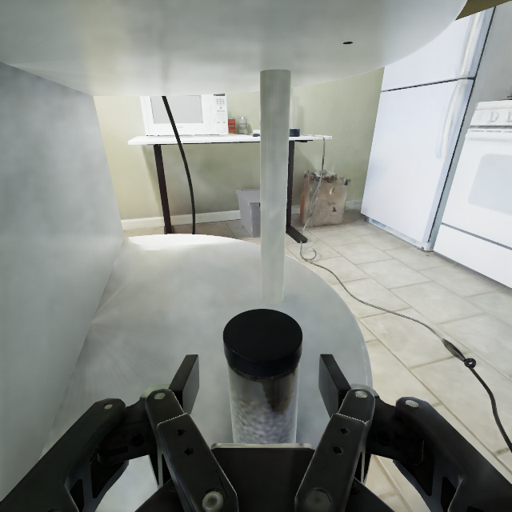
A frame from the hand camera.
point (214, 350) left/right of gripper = left
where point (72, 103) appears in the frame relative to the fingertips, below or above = above
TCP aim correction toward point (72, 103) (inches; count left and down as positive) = (9, -9)
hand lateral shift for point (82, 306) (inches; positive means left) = 7
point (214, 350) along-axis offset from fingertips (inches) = 4
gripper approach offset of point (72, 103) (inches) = 8
